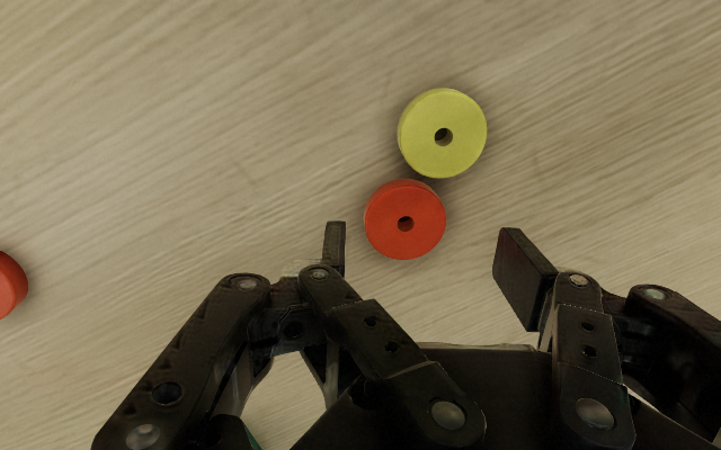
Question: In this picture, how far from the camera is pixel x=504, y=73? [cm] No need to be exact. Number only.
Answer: 18

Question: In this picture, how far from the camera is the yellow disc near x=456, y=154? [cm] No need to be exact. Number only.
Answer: 18

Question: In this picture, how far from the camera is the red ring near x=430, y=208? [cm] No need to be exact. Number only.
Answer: 19

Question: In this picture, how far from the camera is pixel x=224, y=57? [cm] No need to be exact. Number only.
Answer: 17

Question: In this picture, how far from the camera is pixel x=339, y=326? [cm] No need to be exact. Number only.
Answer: 9

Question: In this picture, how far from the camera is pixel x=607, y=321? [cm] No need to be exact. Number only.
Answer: 10

